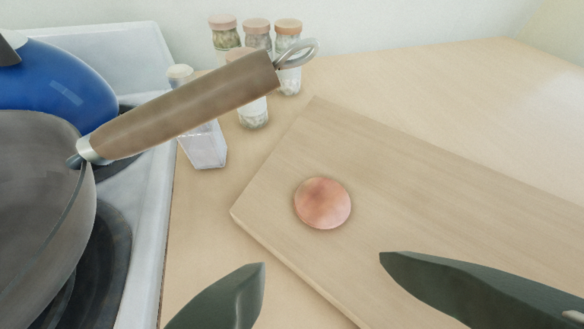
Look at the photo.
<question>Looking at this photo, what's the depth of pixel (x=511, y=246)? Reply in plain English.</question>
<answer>It's 19.0 centimeters away.</answer>
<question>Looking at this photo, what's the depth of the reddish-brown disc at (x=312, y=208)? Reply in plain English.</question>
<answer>It's 20.6 centimeters away.</answer>
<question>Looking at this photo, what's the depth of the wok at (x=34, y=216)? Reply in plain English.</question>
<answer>It's 21.3 centimeters away.</answer>
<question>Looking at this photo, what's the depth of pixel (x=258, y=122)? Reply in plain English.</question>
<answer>It's 32.3 centimeters away.</answer>
